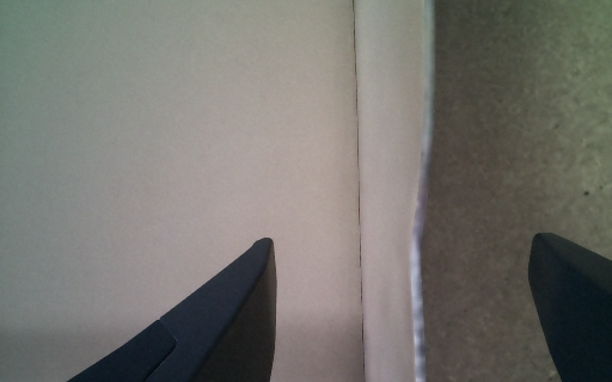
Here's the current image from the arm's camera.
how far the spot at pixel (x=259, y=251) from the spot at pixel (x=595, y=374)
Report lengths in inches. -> 2.0 inches
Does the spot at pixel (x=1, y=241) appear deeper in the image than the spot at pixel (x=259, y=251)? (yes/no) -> Yes
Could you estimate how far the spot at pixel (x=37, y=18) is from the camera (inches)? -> 7.9 inches
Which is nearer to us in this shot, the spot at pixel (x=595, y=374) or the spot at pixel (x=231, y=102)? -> The spot at pixel (x=595, y=374)
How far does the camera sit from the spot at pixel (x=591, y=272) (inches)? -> 3.3 inches
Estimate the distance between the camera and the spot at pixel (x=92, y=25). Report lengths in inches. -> 7.9 inches
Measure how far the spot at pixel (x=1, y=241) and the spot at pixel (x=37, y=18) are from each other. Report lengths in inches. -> 3.0 inches
